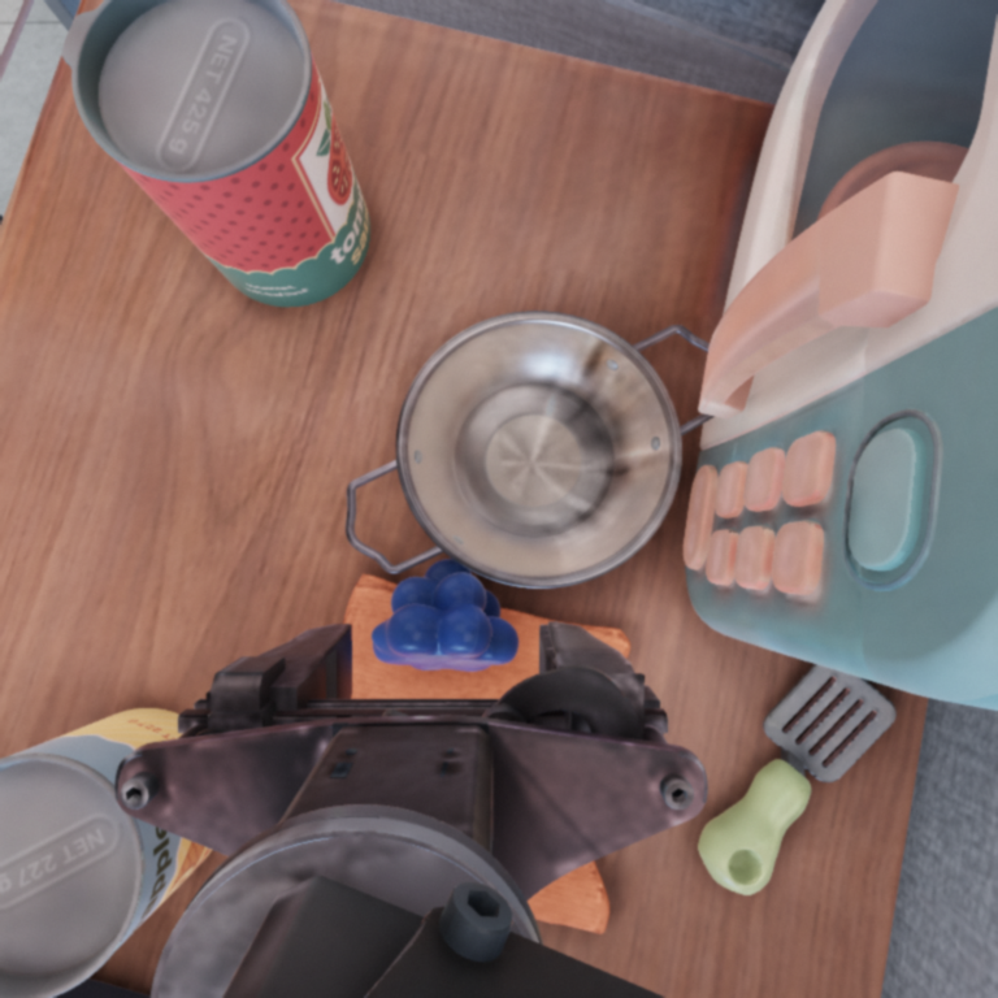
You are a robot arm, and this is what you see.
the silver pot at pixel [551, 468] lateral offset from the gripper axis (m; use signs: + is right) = 0.036
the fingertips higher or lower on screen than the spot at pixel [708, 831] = higher
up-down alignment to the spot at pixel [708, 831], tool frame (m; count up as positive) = -0.072
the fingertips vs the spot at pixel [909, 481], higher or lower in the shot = lower
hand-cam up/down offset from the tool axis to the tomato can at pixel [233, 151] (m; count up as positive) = 0.144
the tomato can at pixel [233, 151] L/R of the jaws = left
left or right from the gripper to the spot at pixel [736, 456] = right
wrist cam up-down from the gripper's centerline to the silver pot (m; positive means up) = 0.056
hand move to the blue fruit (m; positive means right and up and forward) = (-0.004, 0.013, 0.020)
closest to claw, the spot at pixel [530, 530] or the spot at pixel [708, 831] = spot at pixel [530, 530]
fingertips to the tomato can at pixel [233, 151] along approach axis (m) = 0.005
